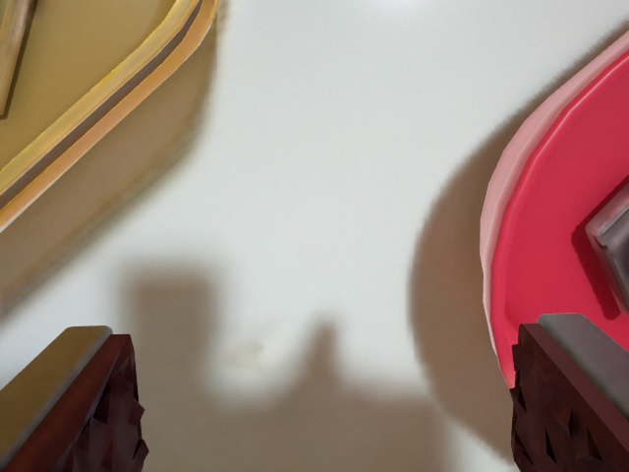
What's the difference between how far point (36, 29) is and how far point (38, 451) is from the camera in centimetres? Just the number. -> 11.5
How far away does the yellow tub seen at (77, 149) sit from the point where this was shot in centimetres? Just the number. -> 13.1
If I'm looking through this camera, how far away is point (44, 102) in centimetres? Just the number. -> 16.7
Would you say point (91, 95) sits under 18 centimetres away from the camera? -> Yes
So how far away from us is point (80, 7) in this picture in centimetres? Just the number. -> 16.3
